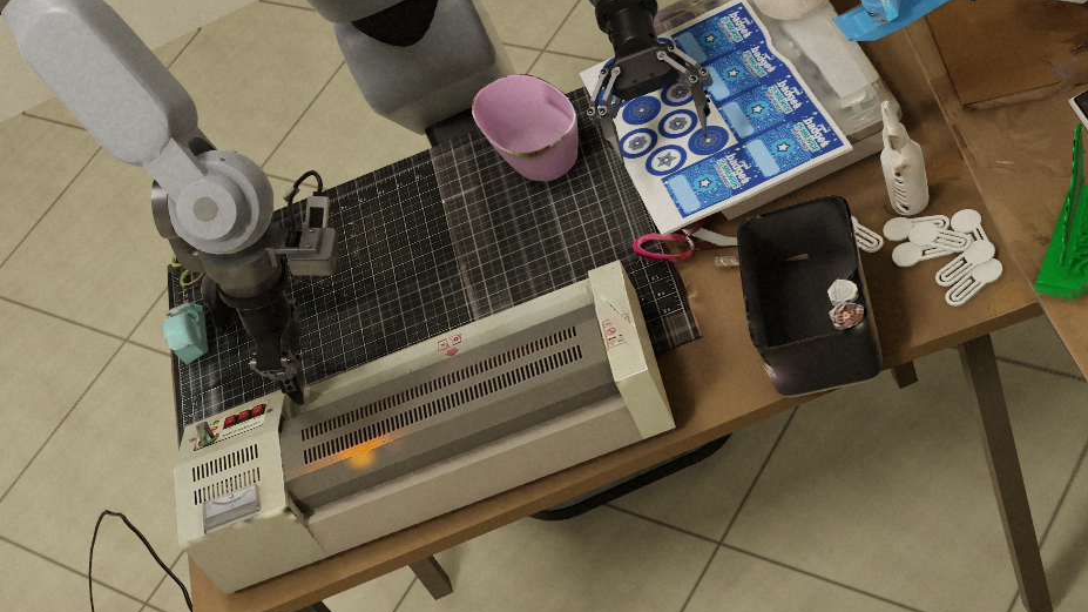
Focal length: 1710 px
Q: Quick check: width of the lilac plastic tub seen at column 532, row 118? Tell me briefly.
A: 0.3 feet
